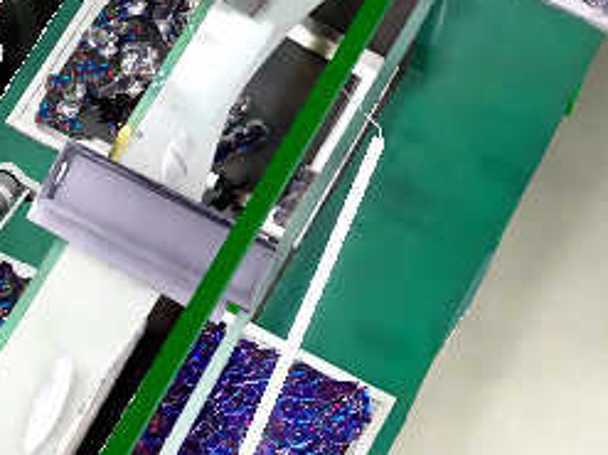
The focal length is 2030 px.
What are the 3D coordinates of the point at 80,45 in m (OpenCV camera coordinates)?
(-0.479, -0.390, 4.385)

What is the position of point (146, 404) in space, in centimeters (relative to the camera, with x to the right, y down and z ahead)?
(-25.0, 28.1, 324.1)

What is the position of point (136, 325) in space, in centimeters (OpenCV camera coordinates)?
(-31.3, 18.4, 382.4)

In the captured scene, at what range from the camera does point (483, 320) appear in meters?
5.086

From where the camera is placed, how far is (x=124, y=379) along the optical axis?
4.201m

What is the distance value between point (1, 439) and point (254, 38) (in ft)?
3.079

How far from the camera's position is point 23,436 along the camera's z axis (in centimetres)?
374.2

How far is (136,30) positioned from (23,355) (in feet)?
3.051

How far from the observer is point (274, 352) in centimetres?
419.6

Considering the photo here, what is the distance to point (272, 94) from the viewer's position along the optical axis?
4440 mm

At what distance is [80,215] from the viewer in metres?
3.851

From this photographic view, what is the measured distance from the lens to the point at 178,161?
12.886ft

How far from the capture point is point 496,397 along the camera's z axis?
5.016 meters

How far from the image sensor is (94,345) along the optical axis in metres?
3.808
